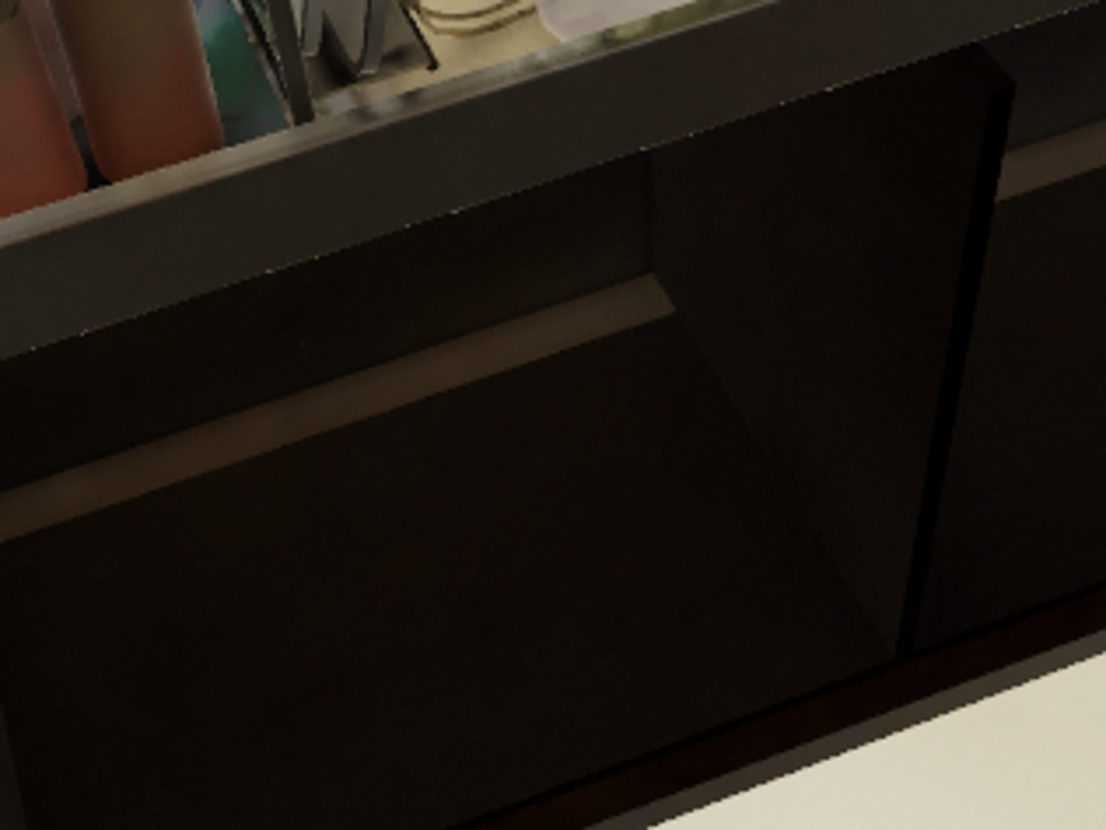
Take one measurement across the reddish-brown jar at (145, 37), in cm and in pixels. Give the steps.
Actual span ≈ 6.9 cm
Edges: (67, 62), (195, 22)
Span in pixels = √((195 - 67)² + (62 - 22)²) = 134 px
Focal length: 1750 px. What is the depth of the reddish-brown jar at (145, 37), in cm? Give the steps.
Depth = focal length × actual span / span in pixels = 1750 × 6.9 / 134 = 90.1 cm
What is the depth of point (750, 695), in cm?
156.8
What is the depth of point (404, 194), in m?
0.95
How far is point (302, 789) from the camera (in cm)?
155.6
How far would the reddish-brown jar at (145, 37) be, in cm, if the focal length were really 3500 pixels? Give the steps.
Depth = focal length × actual span / span in pixels = 3500 × 6.9 / 134 = 180.2 cm
